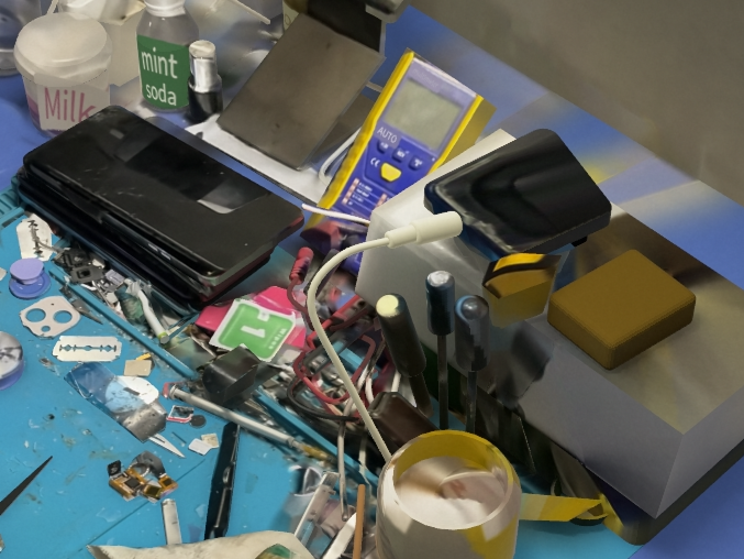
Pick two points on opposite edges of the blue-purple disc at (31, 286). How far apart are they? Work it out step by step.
Real size ≈ 2.9 cm
Endpoints: (10, 290), (51, 283)
Apparent size = √((51 − 10)² + (290 − 283)²) = 42 px
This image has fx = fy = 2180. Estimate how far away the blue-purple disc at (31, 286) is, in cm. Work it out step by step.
Distance = focal length × real size ÷ apparent size = 2180 × 2.9 ÷ 42 = 150.5 cm
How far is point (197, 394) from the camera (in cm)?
146.1
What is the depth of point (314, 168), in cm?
162.8
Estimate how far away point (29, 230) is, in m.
1.574
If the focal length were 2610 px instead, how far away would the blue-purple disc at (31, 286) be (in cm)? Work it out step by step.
Distance = focal length × real size ÷ apparent size = 2610 × 2.9 ÷ 42 = 180.2 cm
